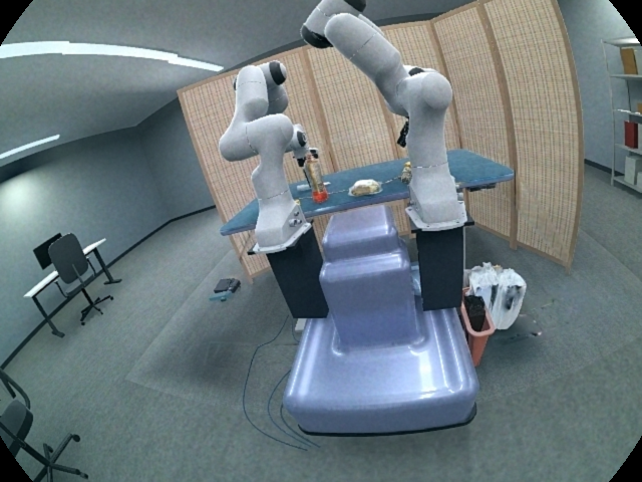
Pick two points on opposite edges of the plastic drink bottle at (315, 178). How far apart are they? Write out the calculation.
Real size: about 21.5 cm
Endpoints: (308, 152), (321, 201)
Size in pixels = sqrt((321 - 308)^2 + (201 - 152)^2) = 51 px
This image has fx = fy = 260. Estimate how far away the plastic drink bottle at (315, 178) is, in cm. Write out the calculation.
Distance from the camera = focal length * real size / size in pixels = 260 * 21.5 / 51 = 109.6 cm
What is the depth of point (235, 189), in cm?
189.0
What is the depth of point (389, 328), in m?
0.712
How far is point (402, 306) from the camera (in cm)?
66.8
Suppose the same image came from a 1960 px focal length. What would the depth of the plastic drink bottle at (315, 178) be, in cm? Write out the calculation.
Distance from the camera = focal length * real size / size in pixels = 1960 * 21.5 / 51 = 826.3 cm
